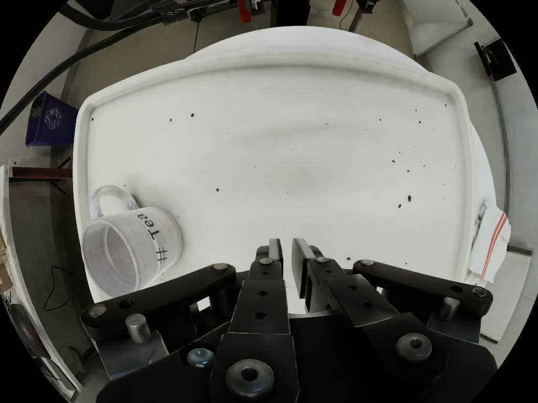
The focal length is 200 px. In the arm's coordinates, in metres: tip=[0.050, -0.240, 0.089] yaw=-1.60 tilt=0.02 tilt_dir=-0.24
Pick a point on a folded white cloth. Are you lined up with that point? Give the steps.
Folded white cloth: pixel (486, 244)
Spot straight below the gripper: (277, 223)
Offset right in the picture: about 0.423 m
Offset up in the picture: about -0.058 m
Picture right, in the arm's axes = (cos(yaw), sin(yaw)) = (cos(-1.60), sin(-1.60)) = (-0.029, -1.000)
Picture up, in the arm's axes = (-sin(yaw), cos(yaw)) = (1.000, -0.029)
Move = offset right * picture right + offset up * picture up = 0.423 * (-0.029, -1.000) + (-0.058) * (1.000, -0.029) = (-0.070, -0.421) m
Target = tip + move = (0.050, -0.240) + (-0.070, -0.421) = (-0.020, -0.661) m
Distance to move = sqrt((-0.070)^2 + (-0.421)^2) = 0.427 m
Lined up (within 0.02 m)? 0.427 >= 0.02, so no
